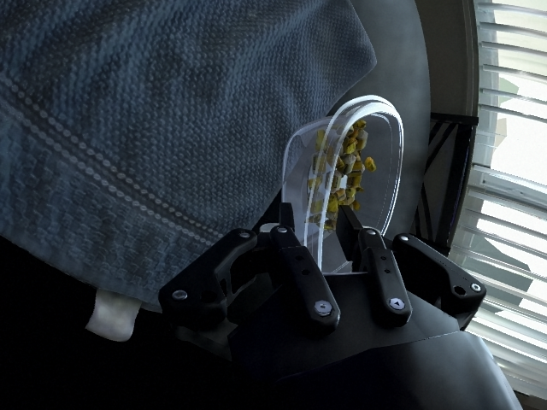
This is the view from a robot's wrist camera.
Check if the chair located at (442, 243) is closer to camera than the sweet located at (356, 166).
no
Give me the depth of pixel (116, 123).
10.6 cm
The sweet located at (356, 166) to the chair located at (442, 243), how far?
66.4 cm
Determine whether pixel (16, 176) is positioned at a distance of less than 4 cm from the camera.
no
